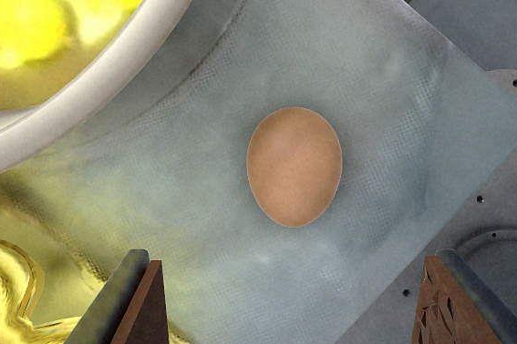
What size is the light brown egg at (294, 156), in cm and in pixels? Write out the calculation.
Real span: about 5.0 cm
Opposite edges: (294, 107), (294, 227)
Span in the image = 227 - 107 = 120 px
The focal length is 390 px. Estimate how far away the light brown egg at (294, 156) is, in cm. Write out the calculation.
Distance from the camera = focal length * real span / span in the image = 390 * 5.0 / 120 = 16.2 cm
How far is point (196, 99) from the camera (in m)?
0.193
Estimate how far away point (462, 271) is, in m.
0.068
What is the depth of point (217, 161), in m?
0.195
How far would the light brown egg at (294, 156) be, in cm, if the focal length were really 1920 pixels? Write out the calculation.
Distance from the camera = focal length * real span / span in the image = 1920 * 5.0 / 120 = 80.0 cm
